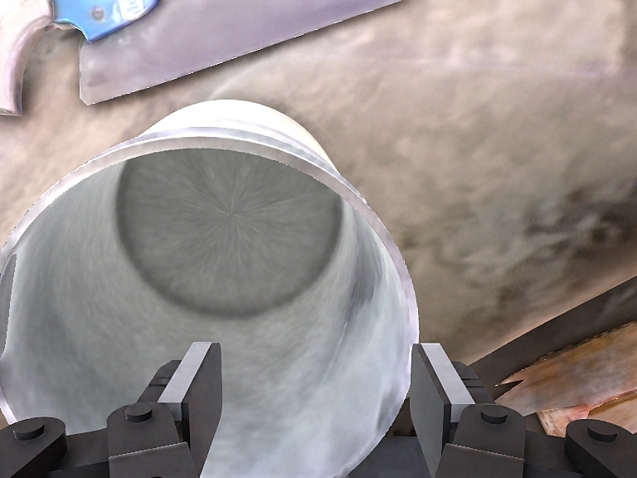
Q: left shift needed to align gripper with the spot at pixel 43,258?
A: Yes
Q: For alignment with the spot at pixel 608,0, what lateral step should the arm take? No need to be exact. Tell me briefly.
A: From here, 21cm to the right.
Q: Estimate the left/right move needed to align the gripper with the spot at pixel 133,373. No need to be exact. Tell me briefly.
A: 11cm to the left, roughly.
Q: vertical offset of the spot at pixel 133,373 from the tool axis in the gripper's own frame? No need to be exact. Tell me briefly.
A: Move the gripper 7cm down.
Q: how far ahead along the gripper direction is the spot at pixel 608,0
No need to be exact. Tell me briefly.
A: I'd say 30cm.
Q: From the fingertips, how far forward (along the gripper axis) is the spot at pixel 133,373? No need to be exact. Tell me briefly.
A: Around 17cm to go.
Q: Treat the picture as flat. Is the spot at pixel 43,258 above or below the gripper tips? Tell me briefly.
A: The spot at pixel 43,258 appears above the gripper tips in the picture.
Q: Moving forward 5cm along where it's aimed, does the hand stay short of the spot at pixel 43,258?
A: Yes
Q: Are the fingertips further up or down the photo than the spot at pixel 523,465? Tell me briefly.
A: The fingertips are further up in the photo.
